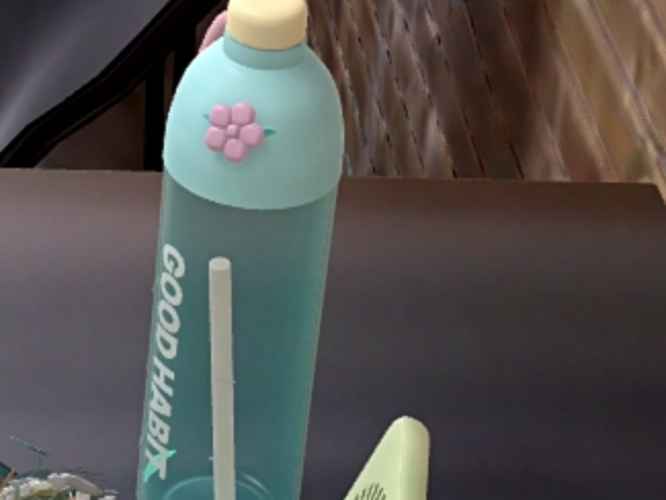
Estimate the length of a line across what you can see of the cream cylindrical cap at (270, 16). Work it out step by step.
True size ≈ 3.4 cm
Edges: (227, 16), (307, 16)
Size in the image = 307 − 227 = 80 px
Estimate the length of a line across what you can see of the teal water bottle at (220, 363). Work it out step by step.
True size ≈ 7.5 cm
Edges: (147, 356), (313, 374)
Size in the image = √((313 − 147)² + (374 − 356)²) = 167 px
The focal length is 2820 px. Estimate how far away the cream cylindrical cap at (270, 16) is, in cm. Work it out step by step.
Distance from the camera = focal length × true size ÷ size in the image = 2820 × 3.4 ÷ 80 = 119.8 cm
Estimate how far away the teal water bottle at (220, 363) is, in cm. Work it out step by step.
Distance from the camera = focal length × true size ÷ size in the image = 2820 × 7.5 ÷ 167 = 126.6 cm
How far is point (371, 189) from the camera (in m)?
1.595
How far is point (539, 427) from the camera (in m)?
1.407
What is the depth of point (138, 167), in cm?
305.1
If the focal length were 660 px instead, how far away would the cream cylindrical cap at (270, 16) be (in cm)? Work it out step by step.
Distance from the camera = focal length × true size ÷ size in the image = 660 × 3.4 ÷ 80 = 28.1 cm
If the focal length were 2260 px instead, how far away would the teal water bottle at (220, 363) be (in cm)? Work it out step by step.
Distance from the camera = focal length × true size ÷ size in the image = 2260 × 7.5 ÷ 167 = 101.5 cm
